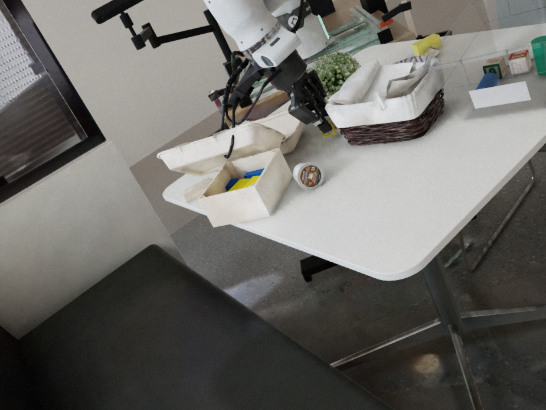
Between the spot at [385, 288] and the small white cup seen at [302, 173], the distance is 0.973 m.
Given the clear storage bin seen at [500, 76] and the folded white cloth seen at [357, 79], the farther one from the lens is the folded white cloth.
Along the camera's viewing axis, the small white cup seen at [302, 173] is 0.917 m out.
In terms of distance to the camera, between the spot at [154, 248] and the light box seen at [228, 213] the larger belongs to the spot at [154, 248].
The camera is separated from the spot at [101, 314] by 1.416 m.
